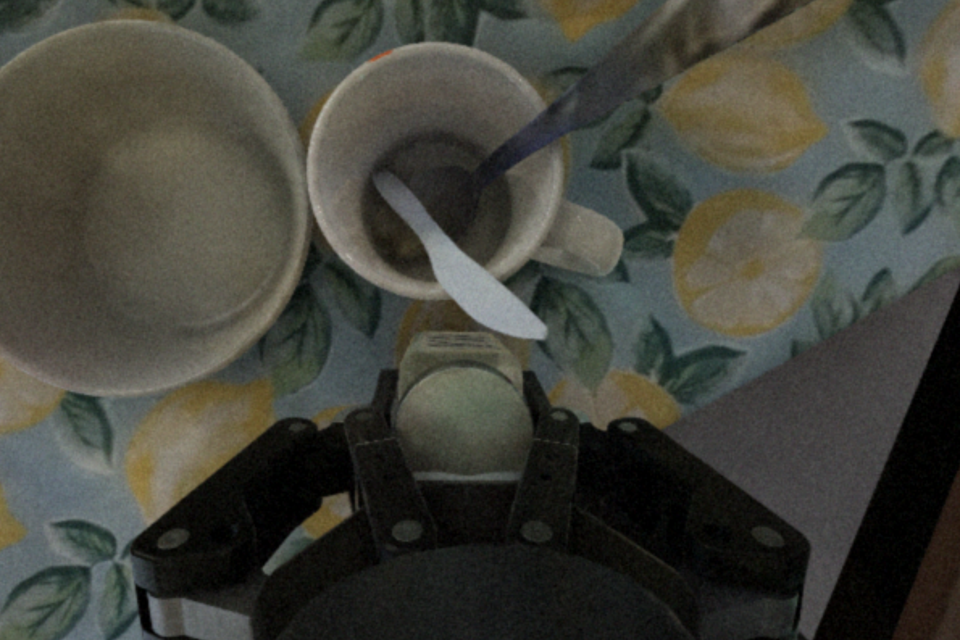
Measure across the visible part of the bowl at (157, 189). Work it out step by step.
Physical span ≈ 14.8 cm
Opposite edges: (99, 22), (145, 396)
Span in pixels = √((145 - 99)² + (396 - 22)²) = 377 px
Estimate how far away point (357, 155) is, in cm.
21.9
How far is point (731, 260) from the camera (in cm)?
26.8
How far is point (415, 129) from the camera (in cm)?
24.7
